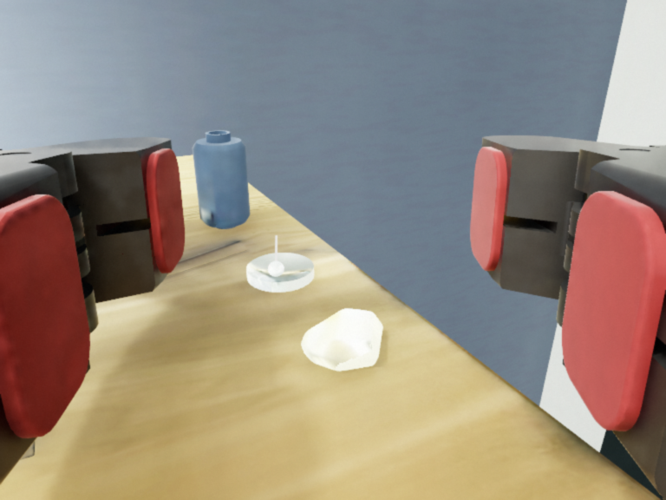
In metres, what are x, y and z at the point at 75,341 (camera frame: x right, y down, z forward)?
(-0.044, 0.016, 0.086)

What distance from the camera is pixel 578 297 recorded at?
8.6 cm

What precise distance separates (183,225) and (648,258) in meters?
0.132

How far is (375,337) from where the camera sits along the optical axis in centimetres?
15.5

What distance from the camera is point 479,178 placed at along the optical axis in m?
0.151

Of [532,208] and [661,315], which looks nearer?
[661,315]

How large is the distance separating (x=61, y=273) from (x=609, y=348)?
86 mm

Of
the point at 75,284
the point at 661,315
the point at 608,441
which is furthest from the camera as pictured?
the point at 608,441

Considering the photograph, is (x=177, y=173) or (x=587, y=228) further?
(x=177, y=173)

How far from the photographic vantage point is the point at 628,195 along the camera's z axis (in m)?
0.074

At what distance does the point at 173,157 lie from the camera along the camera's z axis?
0.150 m

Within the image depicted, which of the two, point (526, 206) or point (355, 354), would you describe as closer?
point (526, 206)

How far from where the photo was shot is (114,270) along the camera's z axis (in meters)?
0.129

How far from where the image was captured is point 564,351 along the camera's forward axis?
3.60 inches

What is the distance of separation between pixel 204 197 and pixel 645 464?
216 millimetres

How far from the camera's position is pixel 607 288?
0.244 feet

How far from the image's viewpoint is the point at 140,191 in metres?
0.128

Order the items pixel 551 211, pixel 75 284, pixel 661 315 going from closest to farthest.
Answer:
pixel 661 315 < pixel 75 284 < pixel 551 211

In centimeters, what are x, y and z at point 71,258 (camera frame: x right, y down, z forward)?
(-4.5, 0.1, 8.6)

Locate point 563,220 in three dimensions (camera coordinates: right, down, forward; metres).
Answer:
(0.057, -0.007, 0.123)

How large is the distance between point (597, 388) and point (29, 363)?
3.30 inches

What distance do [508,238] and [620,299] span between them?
63 mm

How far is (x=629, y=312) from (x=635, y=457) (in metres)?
0.021
